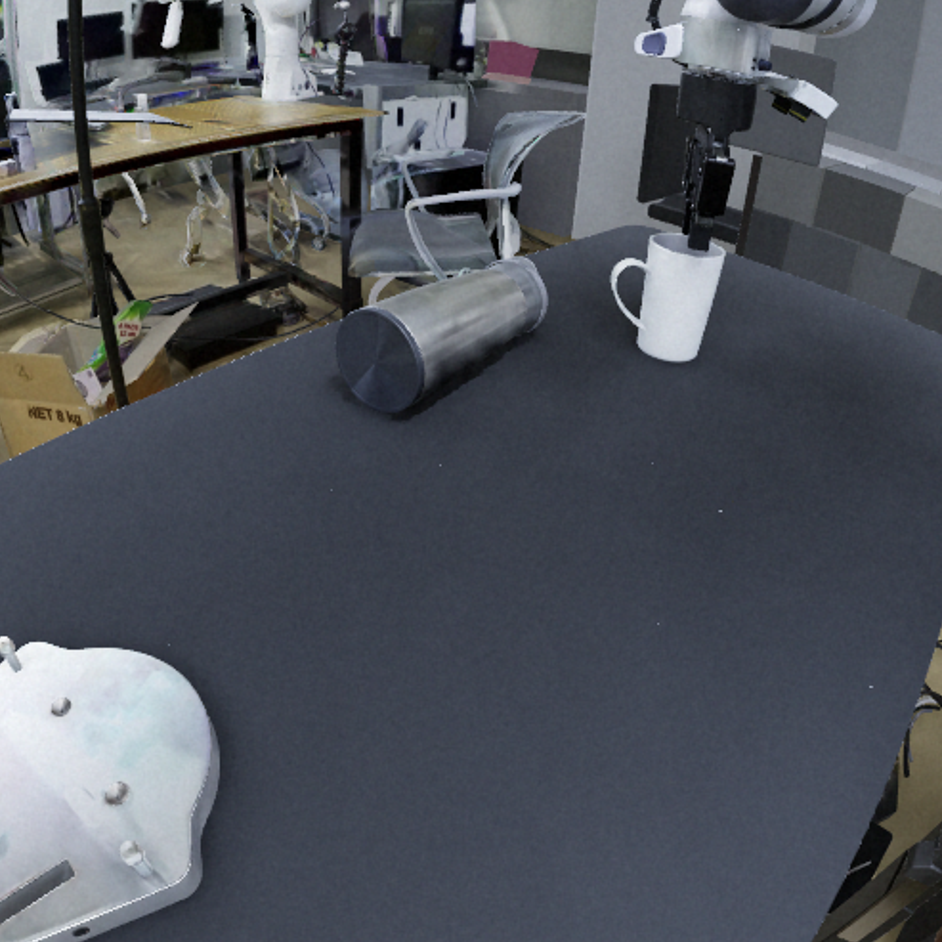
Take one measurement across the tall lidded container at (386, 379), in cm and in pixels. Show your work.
Physical size ≈ 9.1 cm
Edge pixels: (414, 288), (465, 372)
Apparent size = sqrt((465 - 414)^2 + (372 - 288)^2) = 98 px
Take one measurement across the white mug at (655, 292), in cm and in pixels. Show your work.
Physical size ≈ 11.2 cm
Edge pixels: (611, 279), (710, 308)
Apparent size = sqrt((710 - 611)^2 + (308 - 279)^2) = 103 px
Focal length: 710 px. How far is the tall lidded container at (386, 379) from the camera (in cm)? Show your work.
Depth = focal length * physical size / apparent size = 710 * 9.1 / 98 = 65.9 cm
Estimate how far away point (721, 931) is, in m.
0.28
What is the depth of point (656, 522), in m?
0.53
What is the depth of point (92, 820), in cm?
28.0
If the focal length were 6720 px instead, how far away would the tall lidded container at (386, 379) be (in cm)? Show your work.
Depth = focal length * physical size / apparent size = 6720 * 9.1 / 98 = 624.0 cm
